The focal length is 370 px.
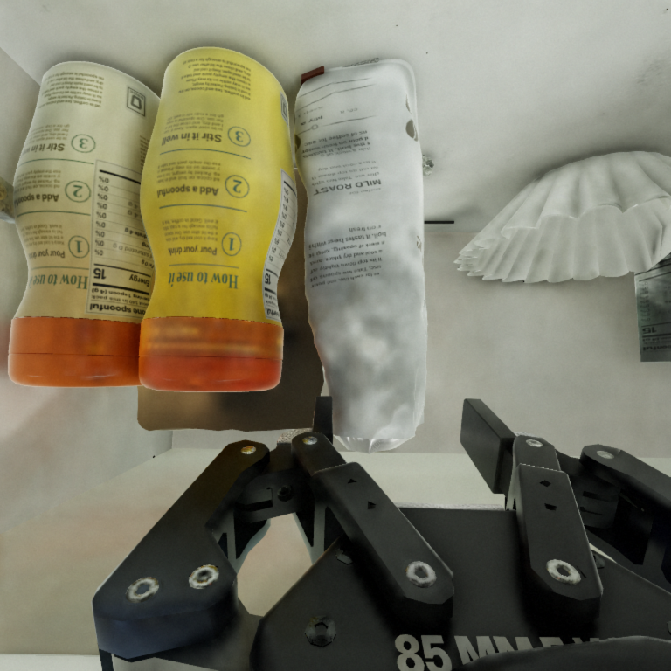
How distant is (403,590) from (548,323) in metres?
0.432

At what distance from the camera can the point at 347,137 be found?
197 mm

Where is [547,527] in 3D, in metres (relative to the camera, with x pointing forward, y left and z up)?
(0.076, -0.044, -0.040)

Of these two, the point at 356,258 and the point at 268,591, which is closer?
the point at 268,591

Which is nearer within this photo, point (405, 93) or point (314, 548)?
point (314, 548)

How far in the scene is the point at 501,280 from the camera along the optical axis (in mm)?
416

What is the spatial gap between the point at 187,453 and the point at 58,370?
9.22 inches

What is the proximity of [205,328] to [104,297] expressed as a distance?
0.067 metres

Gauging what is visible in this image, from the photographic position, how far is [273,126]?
0.635ft

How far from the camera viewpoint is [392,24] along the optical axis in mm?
175

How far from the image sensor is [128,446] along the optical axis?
0.322 metres

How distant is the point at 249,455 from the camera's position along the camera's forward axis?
0.354 feet

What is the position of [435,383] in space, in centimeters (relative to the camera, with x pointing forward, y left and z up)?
(41.5, -11.3, -5.5)

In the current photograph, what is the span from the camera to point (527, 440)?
0.119 metres

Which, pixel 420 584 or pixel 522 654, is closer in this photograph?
pixel 522 654

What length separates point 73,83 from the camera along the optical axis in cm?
19.2

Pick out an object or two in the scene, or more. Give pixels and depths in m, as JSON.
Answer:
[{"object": "yellow canister", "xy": [208, 230], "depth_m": 0.173}, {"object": "coffee bag", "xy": [349, 264], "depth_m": 0.191}, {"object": "white coffee filters", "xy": [581, 224], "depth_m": 0.371}]

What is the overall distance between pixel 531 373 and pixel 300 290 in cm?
29.2
